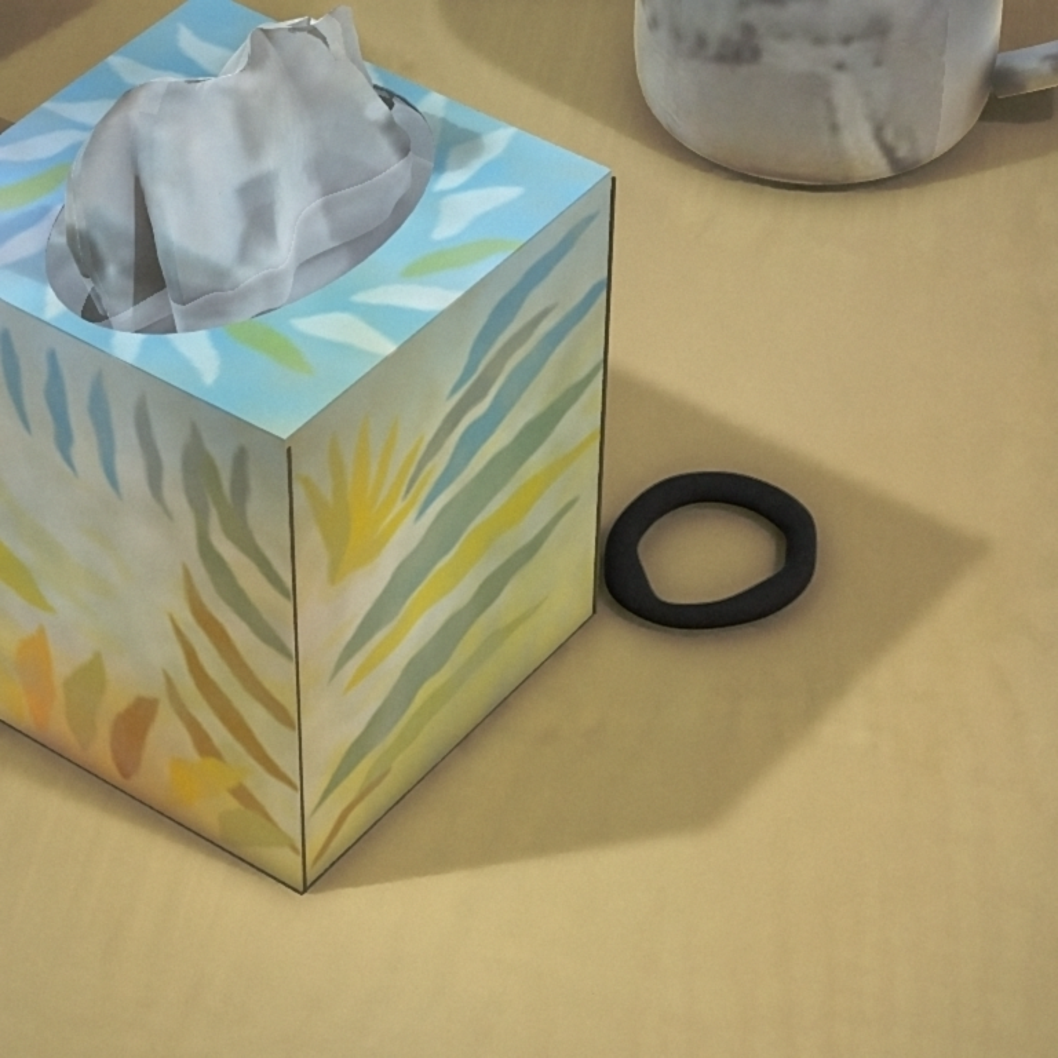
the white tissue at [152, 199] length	7.3 cm
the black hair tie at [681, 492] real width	5.0 cm
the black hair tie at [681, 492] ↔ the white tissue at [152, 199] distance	19.6 cm
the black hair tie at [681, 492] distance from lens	89.8 cm
